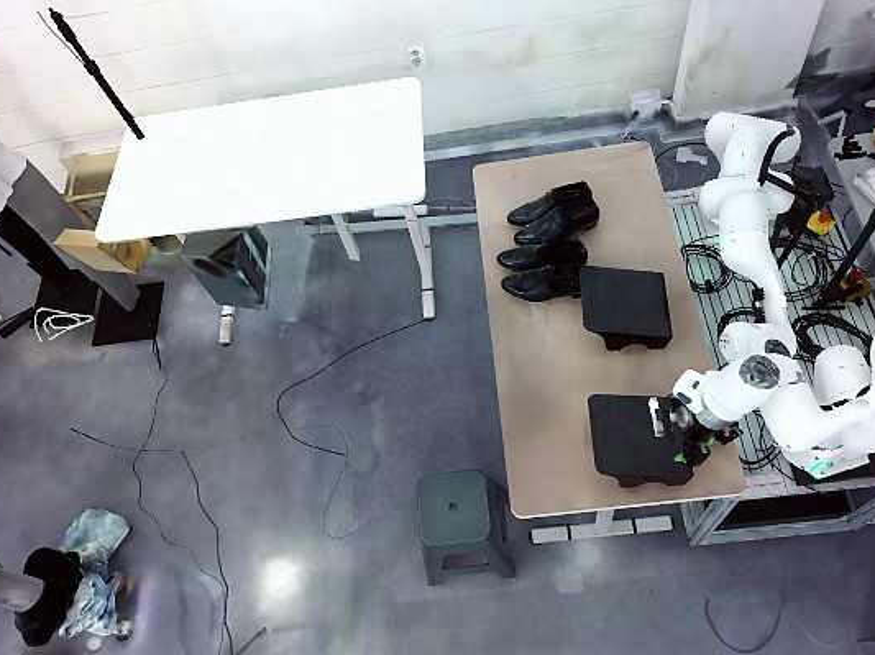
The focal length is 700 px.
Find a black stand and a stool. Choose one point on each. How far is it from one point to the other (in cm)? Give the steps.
Black stand: at (639, 306), depth ≈ 196.5 cm
Stool: at (442, 522), depth ≈ 227.1 cm
Offset across the image ≈ 88.7 cm
Depth offset = 227.1 - 196.5 = 30.6 cm
Straight-line distance = sqrt(offset across the image^2 + depth offset^2) = sqrt(88.7^2 + 30.6^2) = 93.8 cm
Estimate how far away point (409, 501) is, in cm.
278.1
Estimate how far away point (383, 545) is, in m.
2.712
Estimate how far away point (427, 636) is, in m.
2.536
